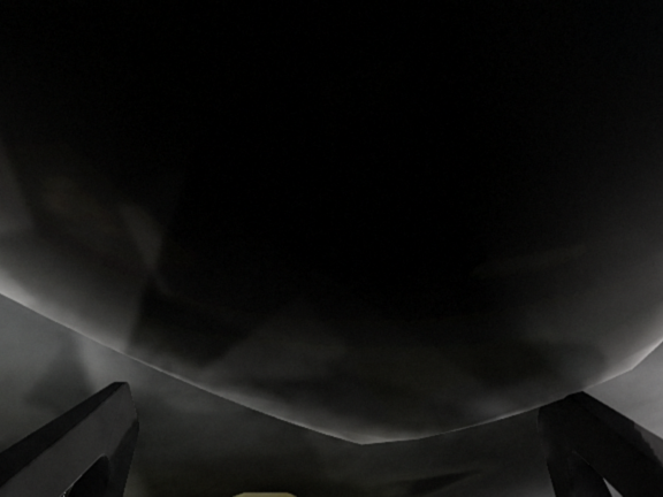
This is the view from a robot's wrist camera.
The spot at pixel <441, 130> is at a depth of 5 cm.
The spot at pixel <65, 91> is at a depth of 5 cm.
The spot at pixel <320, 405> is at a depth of 9 cm.
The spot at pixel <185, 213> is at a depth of 6 cm.
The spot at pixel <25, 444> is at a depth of 8 cm.
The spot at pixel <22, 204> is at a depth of 6 cm.
